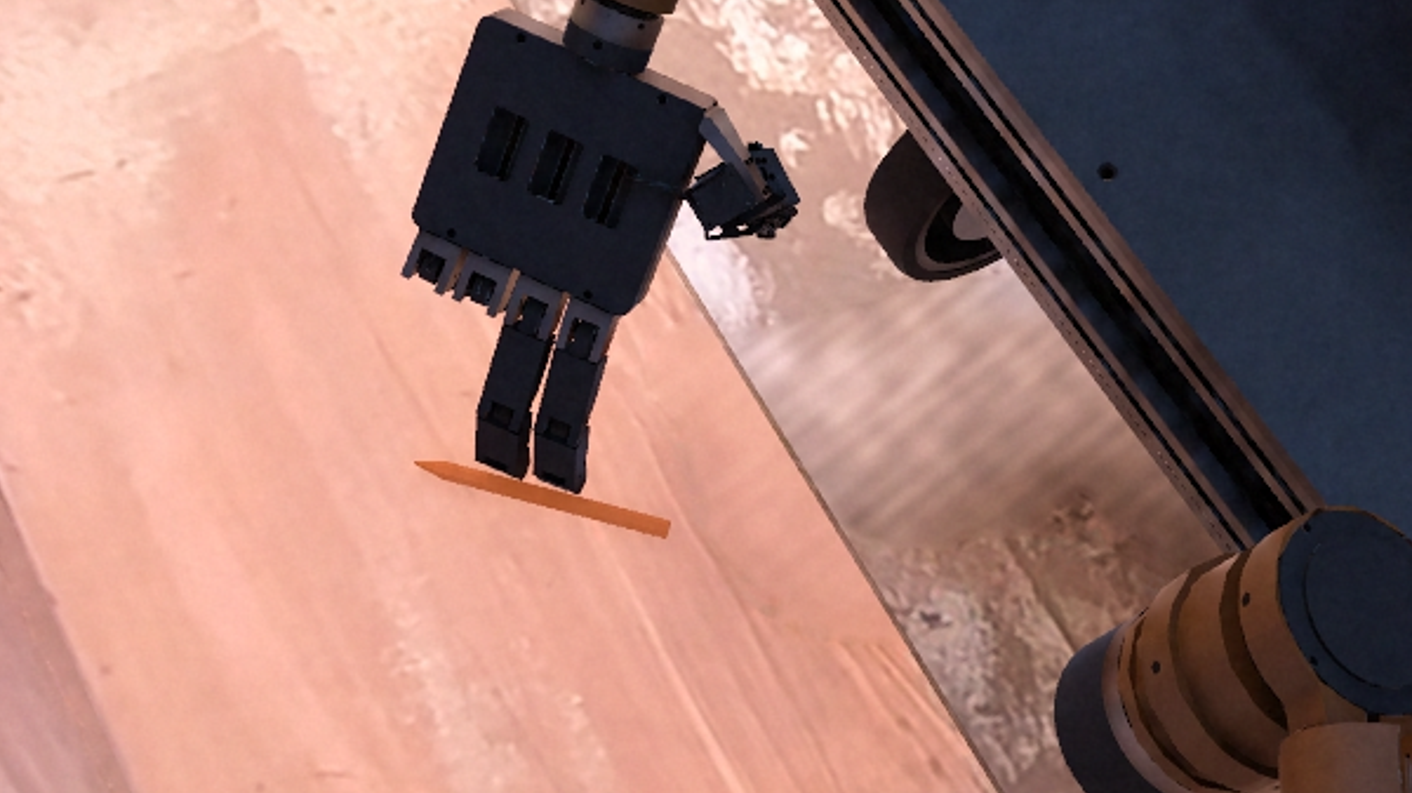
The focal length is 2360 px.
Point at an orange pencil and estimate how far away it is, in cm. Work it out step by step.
Position in the image: (448, 469)
Opposite edges: (414, 462), (667, 529)
Span in the image = sqrt((667 - 414)**2 + (529 - 462)**2) = 262 px
True span ~ 14.9 cm
Depth = focal length * true span / span in the image = 2360 * 14.9 / 262 = 134.2 cm
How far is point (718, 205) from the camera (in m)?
1.171
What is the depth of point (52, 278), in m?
1.389
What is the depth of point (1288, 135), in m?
1.137
